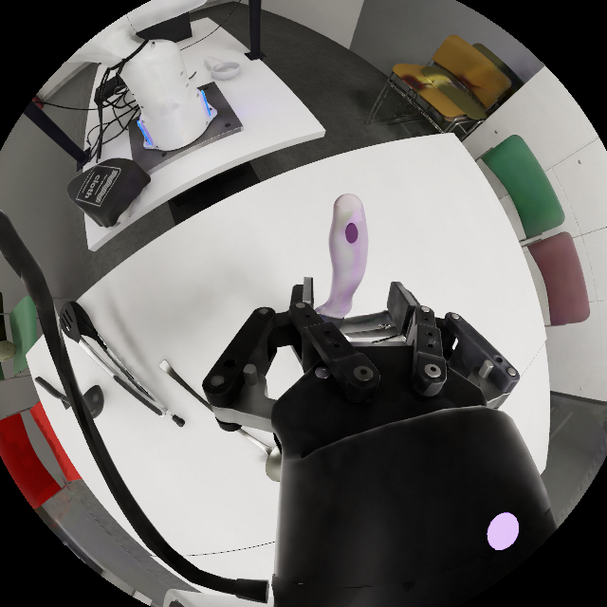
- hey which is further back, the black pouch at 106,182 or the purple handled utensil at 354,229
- The black pouch
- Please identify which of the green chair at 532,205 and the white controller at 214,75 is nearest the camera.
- The white controller
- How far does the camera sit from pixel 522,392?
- 457 millimetres
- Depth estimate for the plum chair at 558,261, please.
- 619 millimetres
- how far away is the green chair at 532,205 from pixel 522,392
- 886 millimetres
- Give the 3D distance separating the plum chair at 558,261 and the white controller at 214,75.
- 1536 millimetres
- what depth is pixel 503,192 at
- 925 millimetres
